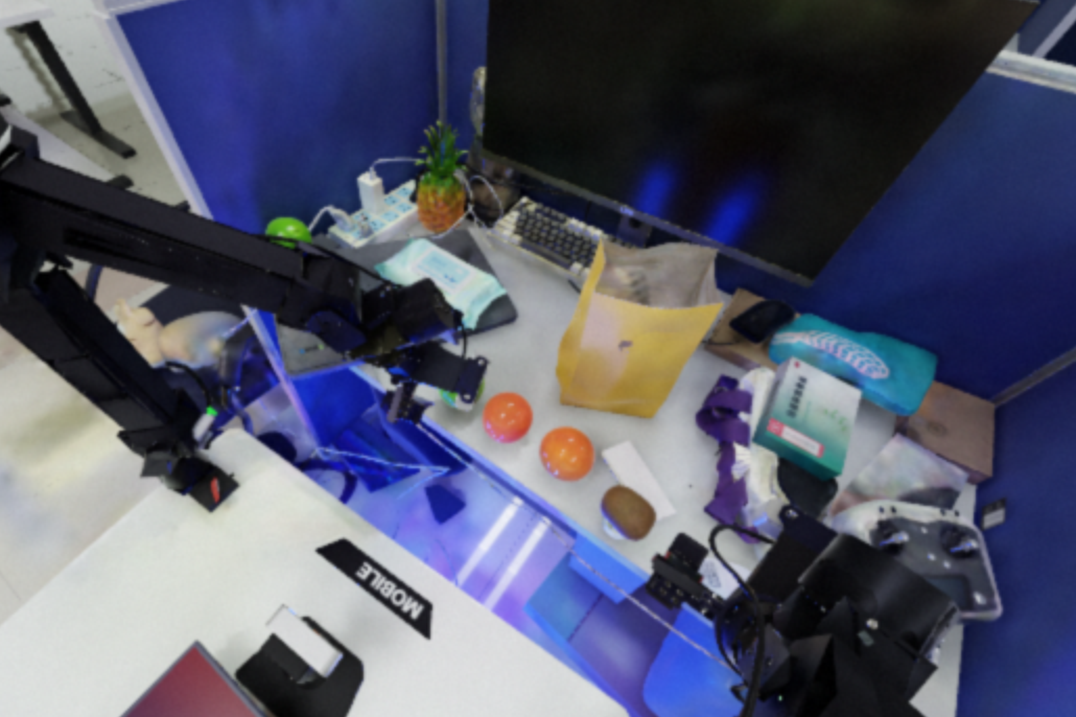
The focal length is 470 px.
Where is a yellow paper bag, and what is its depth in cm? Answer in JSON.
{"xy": [627, 318], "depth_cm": 54.9}
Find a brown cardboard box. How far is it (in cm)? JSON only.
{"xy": [972, 419], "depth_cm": 75.1}
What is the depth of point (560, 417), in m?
0.754
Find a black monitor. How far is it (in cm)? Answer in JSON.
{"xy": [732, 86], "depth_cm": 60.9}
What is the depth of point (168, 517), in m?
0.619
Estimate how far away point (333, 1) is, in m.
0.756
